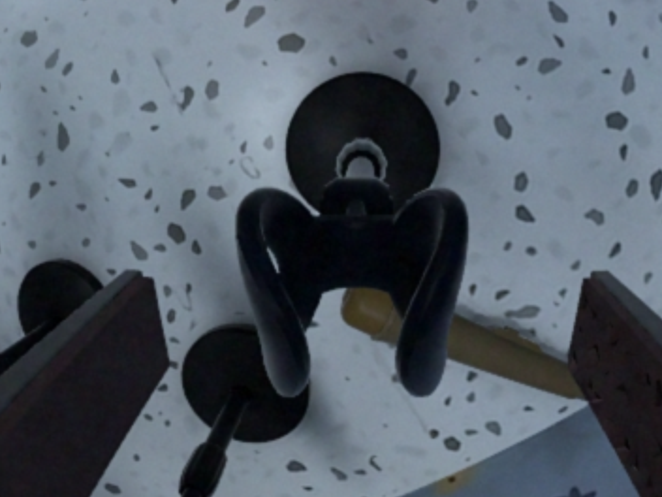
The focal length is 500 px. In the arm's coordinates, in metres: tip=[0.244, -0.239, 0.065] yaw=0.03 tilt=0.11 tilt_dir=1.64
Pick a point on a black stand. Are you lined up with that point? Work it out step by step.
Black stand: at (358, 153)
Going straight down, the gripper lands at: (367, 287)
Offset right in the picture ≈ -0.007 m
Offset up in the picture ≈ 0.023 m
Picture right, in the arm's axes = (cos(yaw), sin(yaw)) = (cos(0.03), sin(0.03)) = (1.000, 0.030)
Picture up, in the arm's axes = (-sin(yaw), cos(yaw)) = (-0.030, 1.000)
Move = offset right * picture right + offset up * picture up = -0.007 * (1.000, 0.030) + 0.023 * (-0.030, 1.000) = (-0.008, 0.023) m
New position = tip + move = (0.244, -0.239) + (-0.008, 0.023) = (0.236, -0.216) m
Length of the move = sqrt((-0.008)^2 + 0.023^2) = 0.024 m
Lined up (within 0.02 m)? 0.024 >= 0.02, so no
